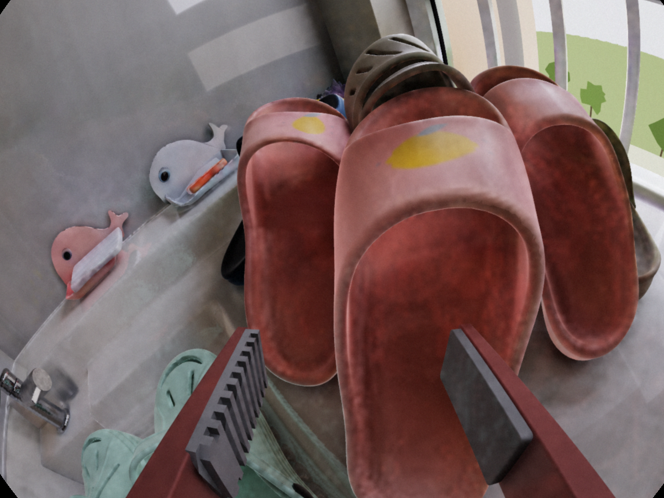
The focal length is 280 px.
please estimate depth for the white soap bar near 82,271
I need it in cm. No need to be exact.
30

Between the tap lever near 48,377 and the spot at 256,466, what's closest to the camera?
spot at 256,466

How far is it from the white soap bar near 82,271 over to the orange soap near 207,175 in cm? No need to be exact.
25

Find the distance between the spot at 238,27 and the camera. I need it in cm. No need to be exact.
35

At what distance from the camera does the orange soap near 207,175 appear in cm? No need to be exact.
37

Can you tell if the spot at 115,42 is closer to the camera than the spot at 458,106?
No

